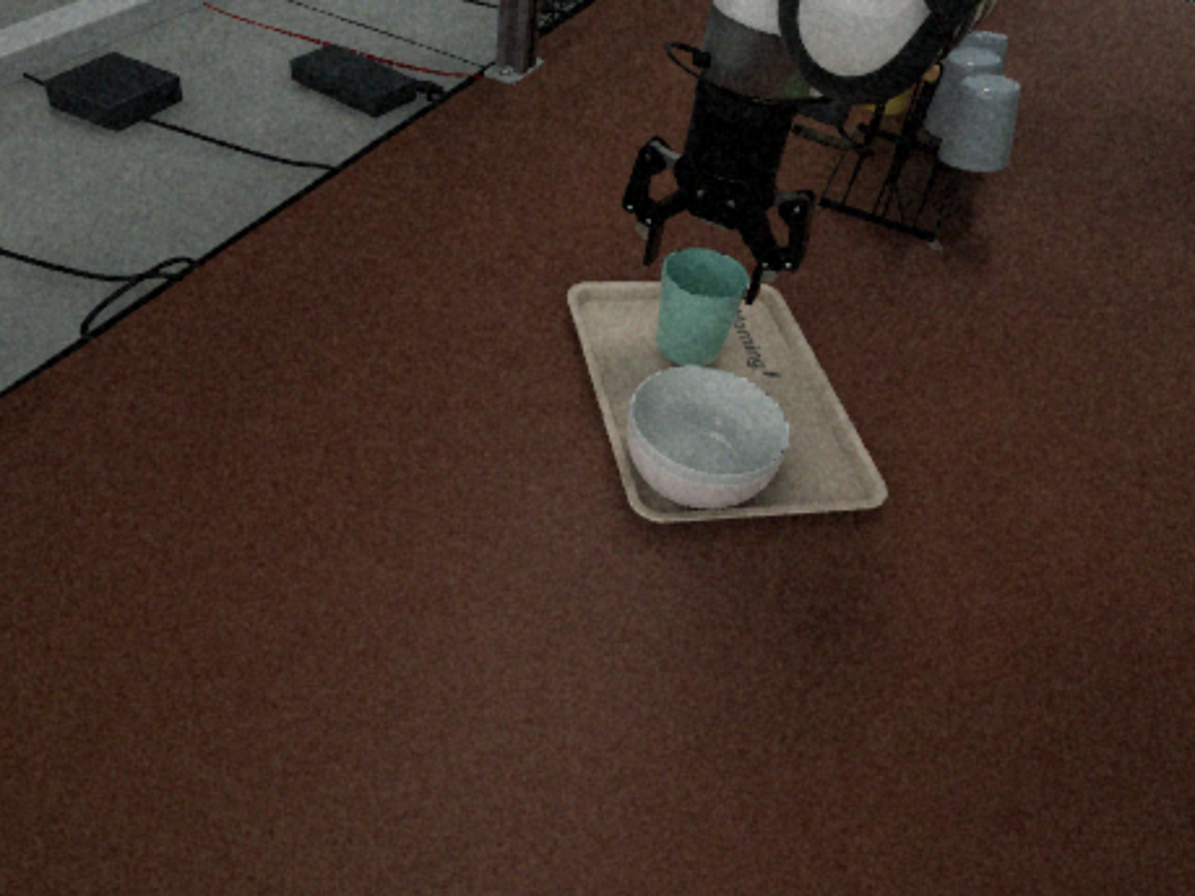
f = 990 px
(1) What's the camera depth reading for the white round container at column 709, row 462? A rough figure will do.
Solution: 76 cm.
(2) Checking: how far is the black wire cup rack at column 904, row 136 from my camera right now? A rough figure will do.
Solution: 104 cm.
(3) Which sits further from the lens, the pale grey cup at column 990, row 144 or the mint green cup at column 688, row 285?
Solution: The pale grey cup.
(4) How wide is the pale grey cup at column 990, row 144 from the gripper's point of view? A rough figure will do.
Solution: 7 cm.
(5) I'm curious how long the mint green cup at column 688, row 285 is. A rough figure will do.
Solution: 10 cm.
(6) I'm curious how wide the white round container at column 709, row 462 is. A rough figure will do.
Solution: 12 cm.
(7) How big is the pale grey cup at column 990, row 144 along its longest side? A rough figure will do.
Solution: 10 cm.
